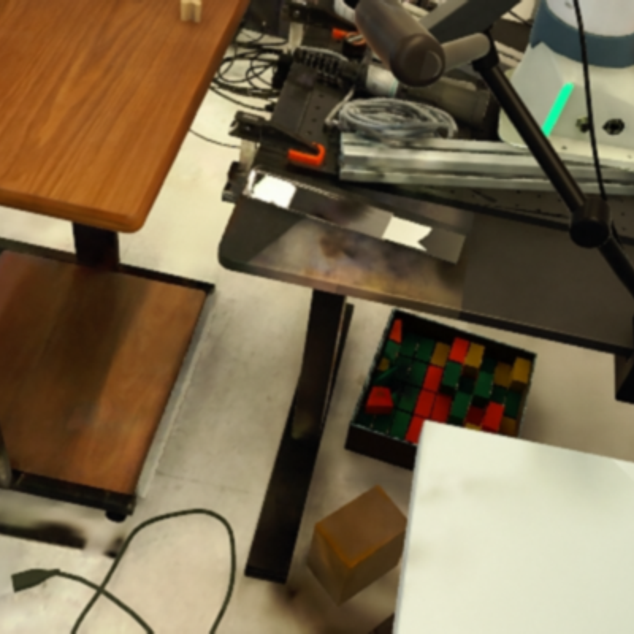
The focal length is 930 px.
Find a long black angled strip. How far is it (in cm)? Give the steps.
Pixel: (282, 190)
Edge pixels: (249, 178), (460, 247)
Span in pixels = √((460 - 249)² + (247 - 178)²) = 222 px
True span ≈ 24.5 cm
Distance = focal length × true span / span in pixels = 930 × 24.5 / 222 = 102.6 cm
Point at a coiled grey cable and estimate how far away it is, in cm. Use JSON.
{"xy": [390, 124], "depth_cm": 101.8}
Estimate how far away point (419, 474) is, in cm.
70.1
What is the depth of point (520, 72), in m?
1.085
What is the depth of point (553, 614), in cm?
64.7
